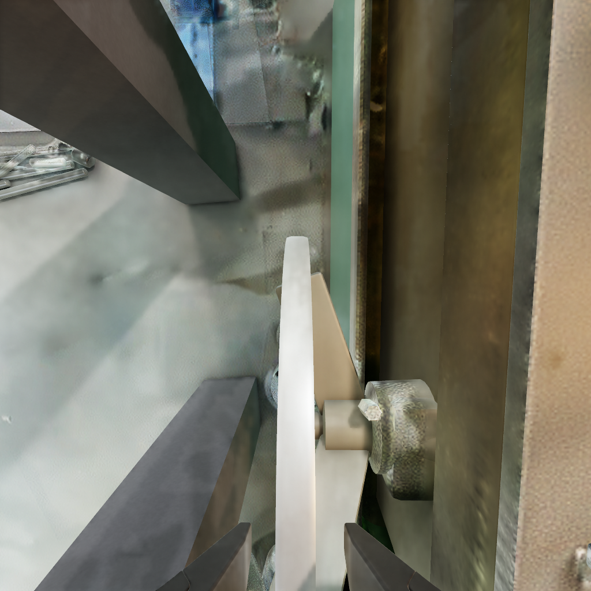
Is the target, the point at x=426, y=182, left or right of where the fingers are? Right.
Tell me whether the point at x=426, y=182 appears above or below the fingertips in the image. Above.
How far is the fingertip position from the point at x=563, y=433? ~102 millimeters.
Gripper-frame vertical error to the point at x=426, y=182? Up by 156 millimeters.
